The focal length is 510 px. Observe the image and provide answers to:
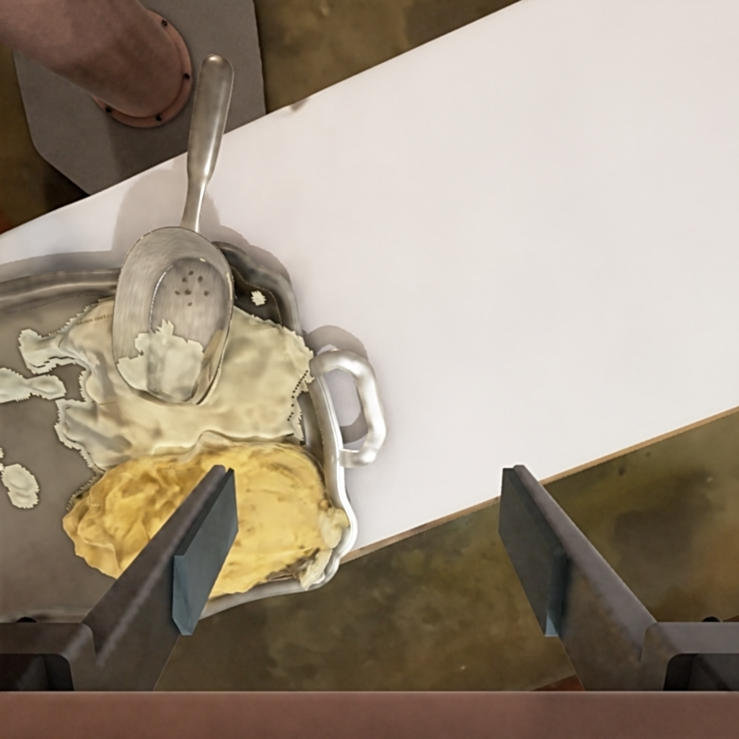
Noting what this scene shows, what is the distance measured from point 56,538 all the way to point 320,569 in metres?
0.263

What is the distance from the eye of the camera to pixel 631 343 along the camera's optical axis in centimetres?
46.9

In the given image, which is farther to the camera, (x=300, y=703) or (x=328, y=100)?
(x=328, y=100)

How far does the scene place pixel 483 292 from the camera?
45.5 cm

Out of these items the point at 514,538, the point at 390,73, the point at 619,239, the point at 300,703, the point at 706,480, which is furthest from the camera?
the point at 706,480

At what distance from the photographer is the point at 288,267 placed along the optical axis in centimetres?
44.6

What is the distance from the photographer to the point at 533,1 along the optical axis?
40.3cm

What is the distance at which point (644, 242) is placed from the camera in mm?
448

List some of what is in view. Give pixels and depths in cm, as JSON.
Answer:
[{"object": "silver metal scoop", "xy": [161, 337], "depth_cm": 42.9}]

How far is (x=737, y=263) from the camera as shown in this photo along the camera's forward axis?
0.454m

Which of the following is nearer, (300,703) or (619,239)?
(300,703)

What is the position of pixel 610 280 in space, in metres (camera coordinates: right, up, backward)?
(0.215, 0.080, -0.455)

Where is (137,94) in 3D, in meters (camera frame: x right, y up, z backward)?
(-0.412, 0.487, -0.905)

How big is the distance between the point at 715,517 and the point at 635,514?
0.207m

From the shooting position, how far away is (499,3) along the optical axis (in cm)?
102.1

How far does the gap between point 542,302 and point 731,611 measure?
55.46 inches

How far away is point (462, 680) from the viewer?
139.9 cm

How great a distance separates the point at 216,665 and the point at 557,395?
1.317 metres
